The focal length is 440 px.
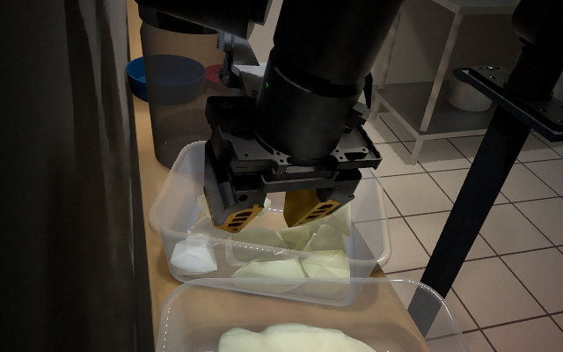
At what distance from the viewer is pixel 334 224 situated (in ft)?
1.227

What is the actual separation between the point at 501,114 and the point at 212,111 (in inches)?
22.73

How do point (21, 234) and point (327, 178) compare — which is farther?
point (327, 178)

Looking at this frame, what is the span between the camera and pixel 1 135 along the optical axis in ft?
0.282

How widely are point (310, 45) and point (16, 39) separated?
0.138 meters

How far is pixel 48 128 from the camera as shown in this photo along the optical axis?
0.125m

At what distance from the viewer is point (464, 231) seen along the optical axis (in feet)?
2.642

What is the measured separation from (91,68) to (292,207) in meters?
0.173

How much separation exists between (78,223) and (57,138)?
3.4 centimetres

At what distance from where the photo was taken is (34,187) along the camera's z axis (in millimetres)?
105

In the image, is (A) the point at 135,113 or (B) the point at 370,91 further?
(A) the point at 135,113

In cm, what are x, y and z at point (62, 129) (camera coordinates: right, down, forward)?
(-7.1, -1.5, 14.3)

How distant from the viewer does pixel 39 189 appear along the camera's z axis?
0.108 metres

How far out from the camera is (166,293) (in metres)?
0.327

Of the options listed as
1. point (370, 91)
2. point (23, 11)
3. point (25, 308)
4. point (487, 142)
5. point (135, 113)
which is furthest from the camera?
point (487, 142)

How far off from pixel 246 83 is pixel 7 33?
7.97 inches

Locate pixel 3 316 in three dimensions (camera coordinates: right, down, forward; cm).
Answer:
(-4.9, 2.5, 7.7)

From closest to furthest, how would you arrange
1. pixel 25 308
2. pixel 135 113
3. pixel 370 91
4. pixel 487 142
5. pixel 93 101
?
pixel 25 308 → pixel 93 101 → pixel 370 91 → pixel 135 113 → pixel 487 142

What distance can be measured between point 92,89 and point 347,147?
15.5cm

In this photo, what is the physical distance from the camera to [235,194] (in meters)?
0.267

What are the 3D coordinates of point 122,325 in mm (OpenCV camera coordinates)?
(-90, 84, 251)

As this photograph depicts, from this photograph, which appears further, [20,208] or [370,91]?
[370,91]

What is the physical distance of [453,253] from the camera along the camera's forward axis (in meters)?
0.840
